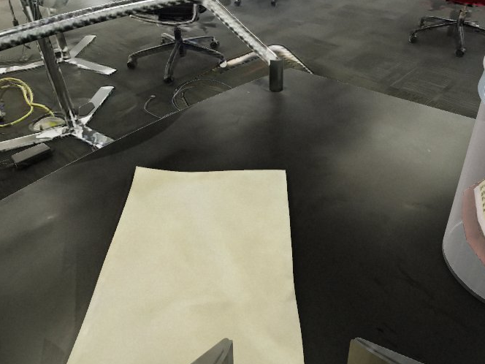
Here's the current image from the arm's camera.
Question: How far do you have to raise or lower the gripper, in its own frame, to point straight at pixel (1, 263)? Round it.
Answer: down: 5 cm

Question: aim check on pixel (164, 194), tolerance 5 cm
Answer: no

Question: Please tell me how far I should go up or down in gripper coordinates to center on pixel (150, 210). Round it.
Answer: down: 4 cm

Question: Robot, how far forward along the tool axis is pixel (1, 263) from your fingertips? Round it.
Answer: 10 cm

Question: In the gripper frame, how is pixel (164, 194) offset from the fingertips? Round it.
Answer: left: 7 cm, down: 3 cm, forward: 14 cm

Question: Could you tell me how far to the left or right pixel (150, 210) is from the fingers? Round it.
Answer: left: 8 cm

